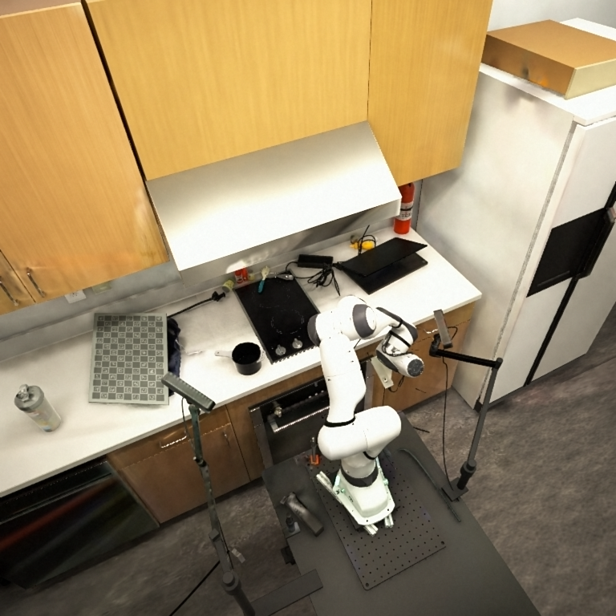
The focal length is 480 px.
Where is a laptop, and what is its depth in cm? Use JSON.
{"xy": [387, 263], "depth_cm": 214.8}
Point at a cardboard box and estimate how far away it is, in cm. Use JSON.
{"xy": [509, 51], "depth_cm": 169.2}
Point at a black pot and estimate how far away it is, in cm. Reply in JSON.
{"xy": [245, 362], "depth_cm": 192.9}
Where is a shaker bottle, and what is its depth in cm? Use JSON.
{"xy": [50, 419], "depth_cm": 171.8}
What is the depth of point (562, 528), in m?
2.258
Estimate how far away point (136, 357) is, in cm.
189.8
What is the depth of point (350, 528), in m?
1.584
